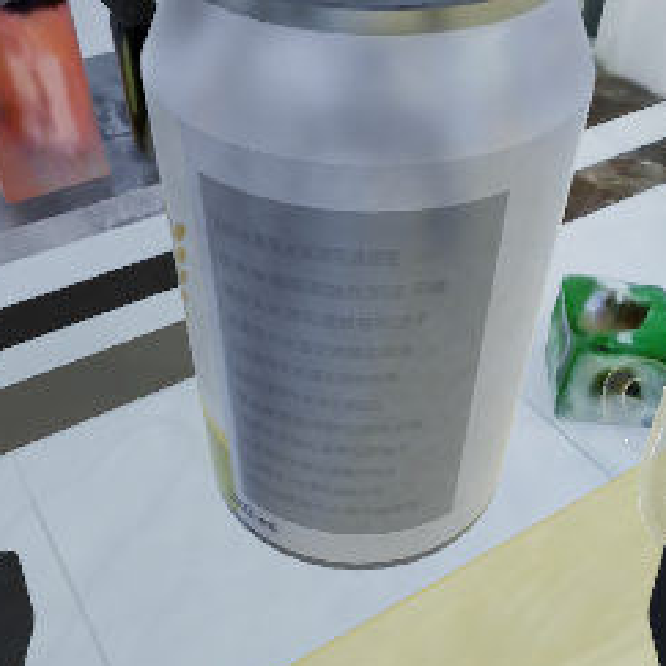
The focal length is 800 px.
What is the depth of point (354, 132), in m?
0.094
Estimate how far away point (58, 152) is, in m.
0.894
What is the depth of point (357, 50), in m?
0.091
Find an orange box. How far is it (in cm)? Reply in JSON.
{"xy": [12, 94], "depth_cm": 82.9}
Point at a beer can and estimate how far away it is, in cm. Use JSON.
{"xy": [346, 111], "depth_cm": 9.3}
